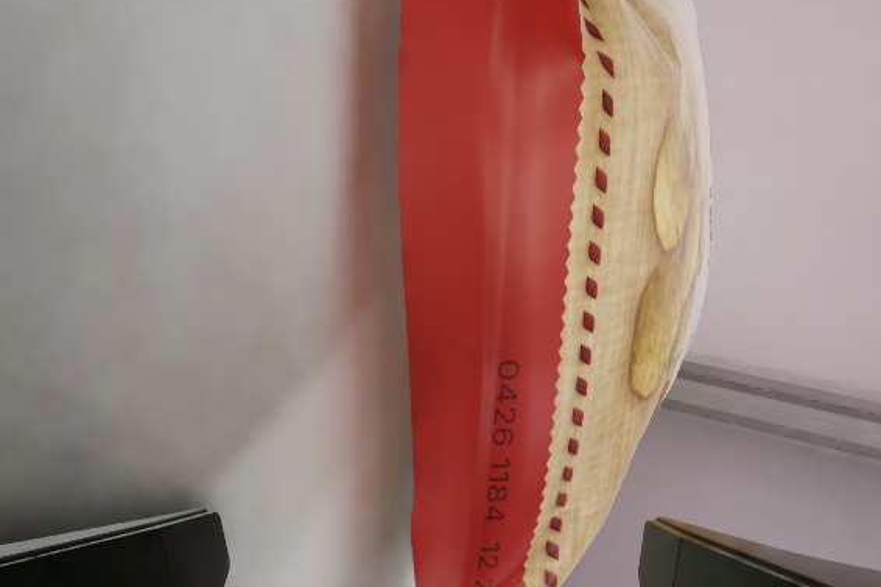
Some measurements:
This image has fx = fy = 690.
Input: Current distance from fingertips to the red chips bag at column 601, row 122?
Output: roughly 7.0 cm
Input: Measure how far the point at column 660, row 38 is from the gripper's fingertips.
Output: roughly 11.1 cm
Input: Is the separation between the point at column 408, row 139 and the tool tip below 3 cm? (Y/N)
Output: N
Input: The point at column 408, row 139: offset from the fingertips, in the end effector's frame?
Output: 0.4 cm to the left, then 4.2 cm up, then 3.3 cm forward
